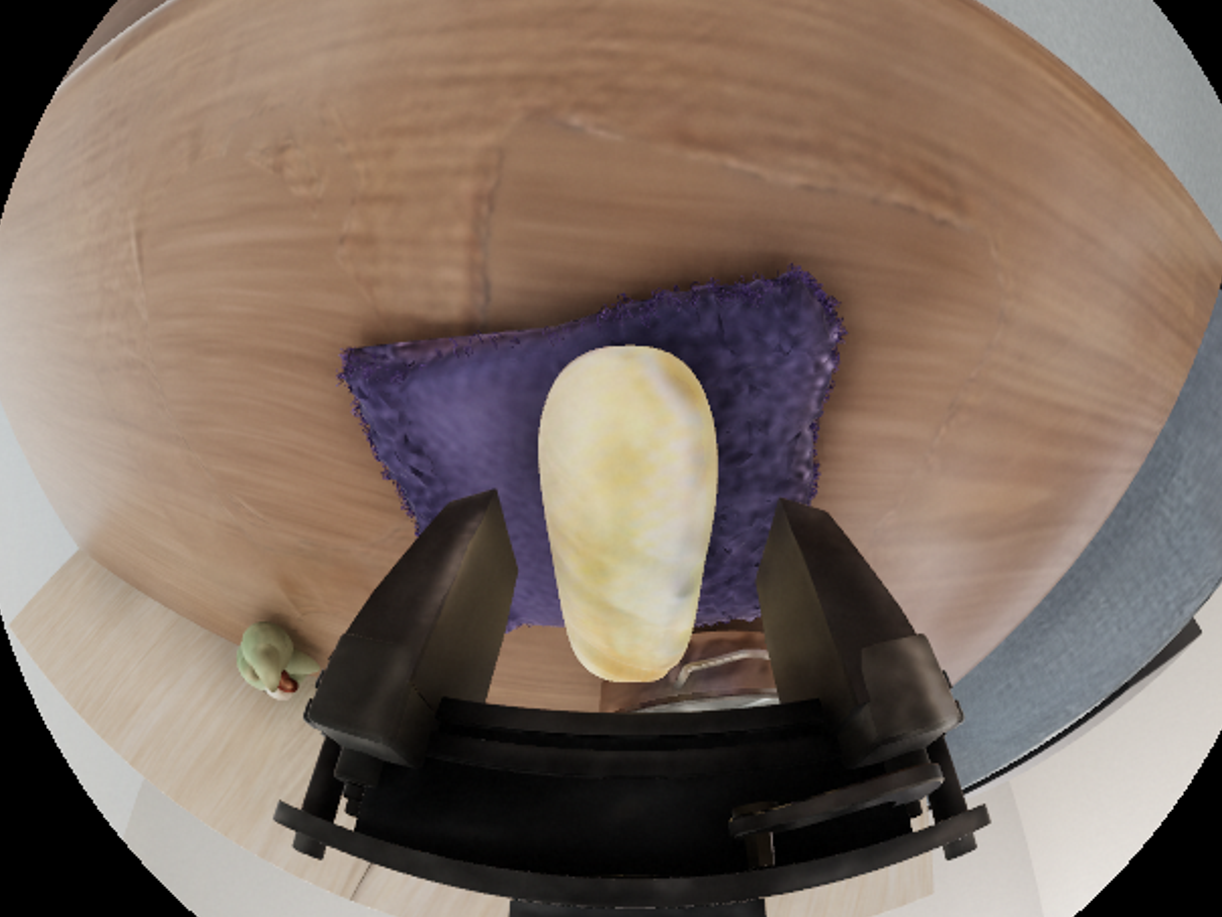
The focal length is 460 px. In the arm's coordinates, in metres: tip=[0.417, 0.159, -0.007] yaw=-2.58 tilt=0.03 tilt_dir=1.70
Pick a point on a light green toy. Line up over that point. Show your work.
Light green toy: at (276, 650)
Where the gripper would land: (635, 483)
Error right in the image: about -0.188 m
Error up in the image: about -0.124 m
Image right, in the arm's axes = (cos(yaw), sin(yaw)) = (cos(-2.58), sin(-2.58)) = (-0.846, -0.533)
Image up, in the arm's axes = (-sin(yaw), cos(yaw)) = (0.533, -0.846)
Move = error right * image right + error up * image up = -0.188 * (-0.846, -0.533) + (-0.124) * (0.533, -0.846) = (0.093, 0.205) m
Goal = tip + move = (0.417, 0.159) + (0.093, 0.205) = (0.510, 0.364) m
Distance to move = sqrt(0.093^2 + 0.205^2) = 0.225 m
Lined up already (within 0.02 m)? 0.225 >= 0.02, so no
